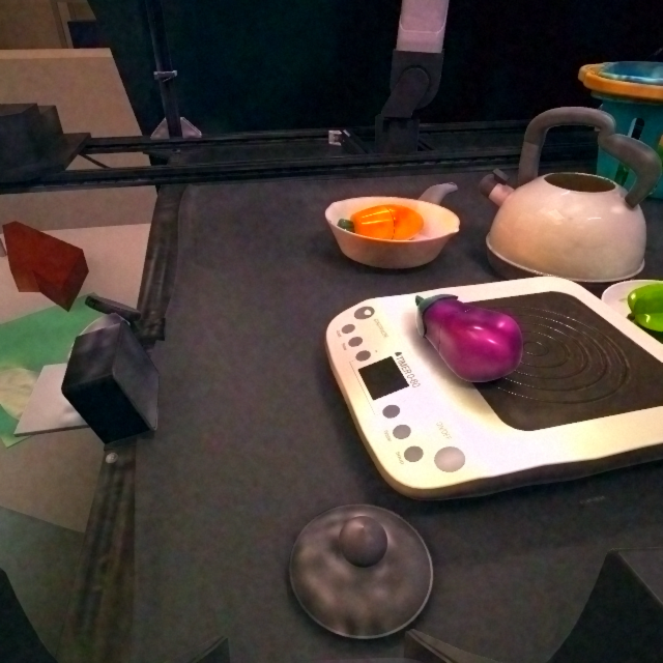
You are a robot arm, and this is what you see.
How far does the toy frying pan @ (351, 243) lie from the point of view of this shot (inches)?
16.6
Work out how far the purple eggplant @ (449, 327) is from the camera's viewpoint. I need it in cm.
25.8
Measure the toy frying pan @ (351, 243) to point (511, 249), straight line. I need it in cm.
13.0
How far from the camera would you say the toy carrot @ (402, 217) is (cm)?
45.9
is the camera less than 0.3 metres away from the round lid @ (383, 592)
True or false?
true
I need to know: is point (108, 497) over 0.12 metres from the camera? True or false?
true
